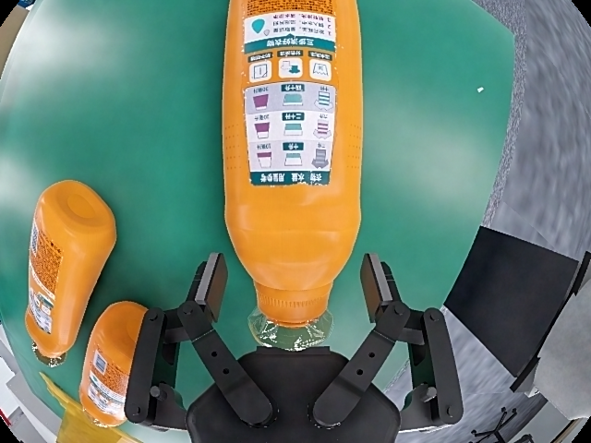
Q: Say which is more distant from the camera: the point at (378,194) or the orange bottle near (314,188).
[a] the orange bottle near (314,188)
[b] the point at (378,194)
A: b
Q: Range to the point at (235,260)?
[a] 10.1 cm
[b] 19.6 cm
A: b
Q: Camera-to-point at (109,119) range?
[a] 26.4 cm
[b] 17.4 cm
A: b
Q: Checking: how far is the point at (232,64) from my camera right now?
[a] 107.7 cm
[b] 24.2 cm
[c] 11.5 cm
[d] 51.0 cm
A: c
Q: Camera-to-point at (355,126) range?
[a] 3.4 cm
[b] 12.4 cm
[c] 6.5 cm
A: b
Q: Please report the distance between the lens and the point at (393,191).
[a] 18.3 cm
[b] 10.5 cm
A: a
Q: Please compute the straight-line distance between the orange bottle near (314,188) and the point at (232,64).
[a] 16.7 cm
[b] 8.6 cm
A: b
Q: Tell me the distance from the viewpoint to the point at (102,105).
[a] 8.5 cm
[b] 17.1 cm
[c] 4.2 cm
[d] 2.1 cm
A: b
